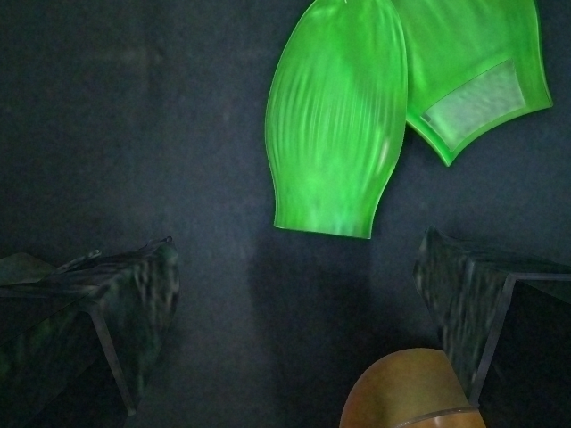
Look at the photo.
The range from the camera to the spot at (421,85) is 3.7 inches.
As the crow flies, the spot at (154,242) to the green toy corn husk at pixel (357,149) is 1.9 inches.
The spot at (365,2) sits 3.4 inches from the camera.
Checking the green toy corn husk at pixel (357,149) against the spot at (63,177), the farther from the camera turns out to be the spot at (63,177).
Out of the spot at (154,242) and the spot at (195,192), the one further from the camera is the spot at (195,192).
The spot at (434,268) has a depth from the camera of 2.8 inches.
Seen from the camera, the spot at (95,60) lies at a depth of 4.0 inches.
